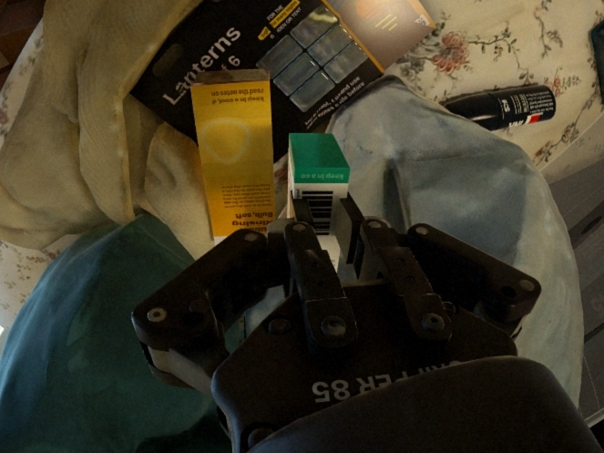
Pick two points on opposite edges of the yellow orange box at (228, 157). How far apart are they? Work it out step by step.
Real span ≈ 4.8 cm
Edges: (200, 159), (273, 155)
Apparent span = √((273 − 200)² + (159 − 155)²) = 73 px
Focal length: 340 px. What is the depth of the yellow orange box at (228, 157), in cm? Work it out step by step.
Depth = focal length × real span / apparent span = 340 × 4.8 / 73 = 22.4 cm
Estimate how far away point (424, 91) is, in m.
0.254
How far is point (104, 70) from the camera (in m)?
0.179
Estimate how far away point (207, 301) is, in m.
0.088
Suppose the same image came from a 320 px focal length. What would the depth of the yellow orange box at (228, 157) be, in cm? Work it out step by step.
Depth = focal length × real span / apparent span = 320 × 4.8 / 73 = 21.0 cm
